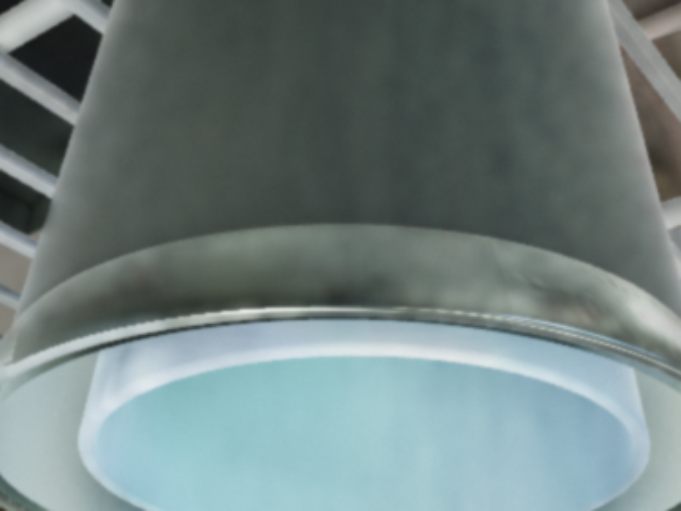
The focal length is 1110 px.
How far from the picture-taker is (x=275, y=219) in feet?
0.273

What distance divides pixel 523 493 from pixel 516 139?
0.048m

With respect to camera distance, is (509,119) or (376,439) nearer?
(509,119)

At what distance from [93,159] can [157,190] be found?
0.012 meters

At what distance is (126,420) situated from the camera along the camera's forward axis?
11.1 centimetres

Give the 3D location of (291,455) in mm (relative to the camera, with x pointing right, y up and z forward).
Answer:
(-6, -23, 129)

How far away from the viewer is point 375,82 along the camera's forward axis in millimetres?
91

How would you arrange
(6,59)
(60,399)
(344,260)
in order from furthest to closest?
(6,59), (60,399), (344,260)

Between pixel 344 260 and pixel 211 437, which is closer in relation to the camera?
pixel 344 260

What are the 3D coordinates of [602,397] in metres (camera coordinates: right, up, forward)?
(0.021, -0.012, 0.089)

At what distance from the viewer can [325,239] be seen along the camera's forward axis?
0.264ft

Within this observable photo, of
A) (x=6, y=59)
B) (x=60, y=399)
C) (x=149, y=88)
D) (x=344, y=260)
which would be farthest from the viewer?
(x=6, y=59)

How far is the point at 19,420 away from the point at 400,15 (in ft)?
0.180

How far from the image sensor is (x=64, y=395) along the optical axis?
0.400 ft

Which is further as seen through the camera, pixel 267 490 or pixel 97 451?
pixel 267 490

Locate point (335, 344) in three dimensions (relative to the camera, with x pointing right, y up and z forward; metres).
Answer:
(0.000, -0.007, 0.082)

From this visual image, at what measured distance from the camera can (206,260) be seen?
8.1cm

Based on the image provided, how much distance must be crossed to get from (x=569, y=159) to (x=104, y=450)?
5.1 cm

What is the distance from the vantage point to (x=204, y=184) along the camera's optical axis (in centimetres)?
8.7

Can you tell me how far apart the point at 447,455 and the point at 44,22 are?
0.284 feet

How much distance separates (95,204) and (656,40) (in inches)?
15.52

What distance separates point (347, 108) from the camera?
0.292ft

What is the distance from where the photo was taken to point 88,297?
3.28 inches
